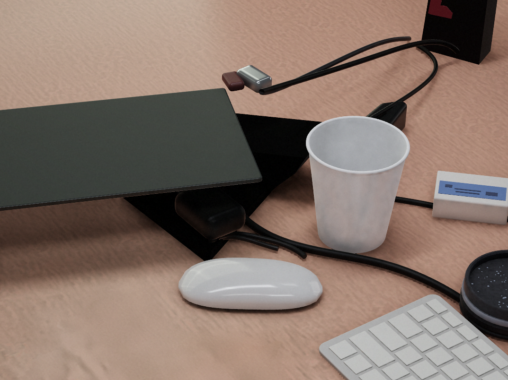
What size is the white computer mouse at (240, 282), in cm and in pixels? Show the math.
Real size ≈ 11.1 cm
Edge pixels: (178, 281), (321, 285)
Apparent size = sqrt((321 - 178)^2 + (285 - 281)^2) = 143 px
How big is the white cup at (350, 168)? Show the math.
Real size ≈ 10.9 cm
Edge pixels: (329, 247), (365, 116)
Apparent size = sqrt((365 - 329)^2 + (247 - 116)^2) = 136 px
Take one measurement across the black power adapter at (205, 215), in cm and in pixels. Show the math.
Real size ≈ 4.0 cm
Edge pixels: (195, 228), (225, 192)
Apparent size = sqrt((225 - 195)^2 + (228 - 192)^2) = 47 px
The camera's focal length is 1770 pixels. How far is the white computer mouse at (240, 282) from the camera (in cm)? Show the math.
Distance from the camera = focal length * real size / apparent size = 1770 * 11.1 / 143 = 137.4 cm
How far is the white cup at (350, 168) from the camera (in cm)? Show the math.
Distance from the camera = focal length * real size / apparent size = 1770 * 10.9 / 136 = 141.9 cm
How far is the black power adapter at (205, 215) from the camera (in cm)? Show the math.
Distance from the camera = focal length * real size / apparent size = 1770 * 4.0 / 47 = 150.6 cm
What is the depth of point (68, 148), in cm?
140.1
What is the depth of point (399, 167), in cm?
138.5
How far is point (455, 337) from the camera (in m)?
1.328
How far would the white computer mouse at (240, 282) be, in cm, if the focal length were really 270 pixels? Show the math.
Distance from the camera = focal length * real size / apparent size = 270 * 11.1 / 143 = 21.0 cm
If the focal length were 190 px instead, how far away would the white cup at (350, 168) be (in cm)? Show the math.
Distance from the camera = focal length * real size / apparent size = 190 * 10.9 / 136 = 15.2 cm
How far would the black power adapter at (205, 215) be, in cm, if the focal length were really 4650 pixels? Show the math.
Distance from the camera = focal length * real size / apparent size = 4650 * 4.0 / 47 = 395.7 cm
